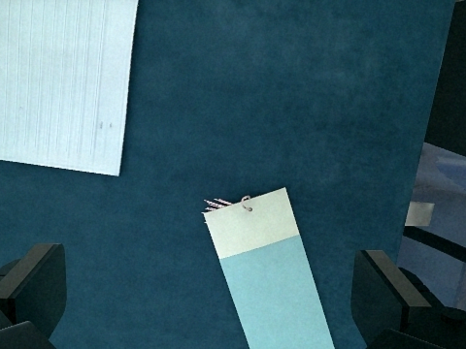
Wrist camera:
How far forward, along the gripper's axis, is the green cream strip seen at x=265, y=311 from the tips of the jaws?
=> 0.240 meters along the approach axis.
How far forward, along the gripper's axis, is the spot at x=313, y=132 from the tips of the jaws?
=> 0.246 meters along the approach axis.
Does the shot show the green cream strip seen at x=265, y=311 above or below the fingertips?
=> The green cream strip seen at x=265, y=311 appears below the fingertips in the shot.
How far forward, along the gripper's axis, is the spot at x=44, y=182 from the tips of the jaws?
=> 0.242 meters along the approach axis.
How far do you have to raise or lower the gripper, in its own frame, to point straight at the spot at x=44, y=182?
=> It's 0.033 meters down in the gripper's frame.
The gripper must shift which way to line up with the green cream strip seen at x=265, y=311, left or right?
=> I'm going with right.
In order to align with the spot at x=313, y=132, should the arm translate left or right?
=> My answer: right.
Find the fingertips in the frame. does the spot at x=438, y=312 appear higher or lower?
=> The spot at x=438, y=312 is lower in the frame.
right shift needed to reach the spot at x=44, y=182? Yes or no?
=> no
